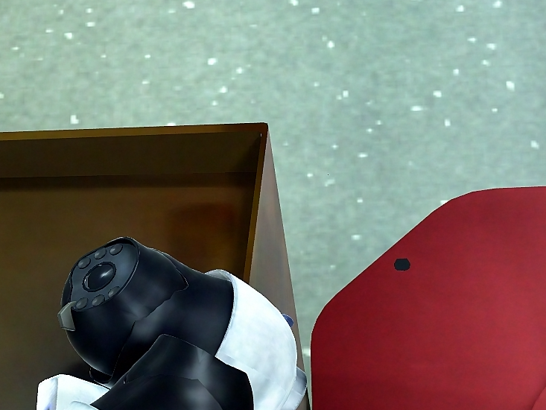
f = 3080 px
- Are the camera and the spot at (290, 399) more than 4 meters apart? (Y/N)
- N.
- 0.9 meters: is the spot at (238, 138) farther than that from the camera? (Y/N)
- Y.
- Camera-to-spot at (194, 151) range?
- The spot at (194, 151) sits about 2.16 meters away.
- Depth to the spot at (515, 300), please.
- 2.43 meters.
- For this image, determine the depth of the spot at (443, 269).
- It's about 2.45 meters away.
